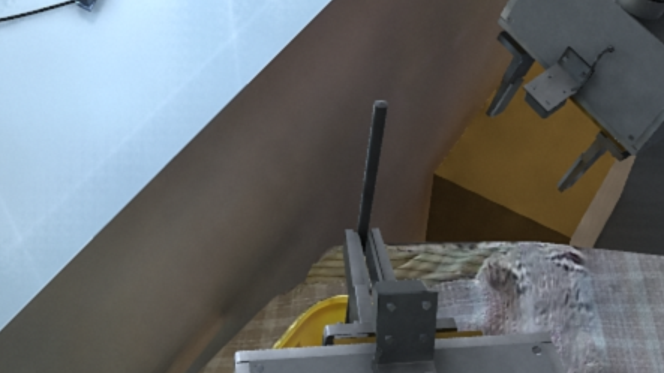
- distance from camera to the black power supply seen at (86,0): 818 mm
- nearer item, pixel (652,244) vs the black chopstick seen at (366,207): the black chopstick seen at (366,207)
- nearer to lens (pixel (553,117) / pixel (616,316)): pixel (616,316)
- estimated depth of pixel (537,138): 1432 mm
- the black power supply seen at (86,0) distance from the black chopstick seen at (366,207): 459 mm
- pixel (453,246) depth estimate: 886 mm
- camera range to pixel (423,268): 863 mm
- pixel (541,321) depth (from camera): 826 mm
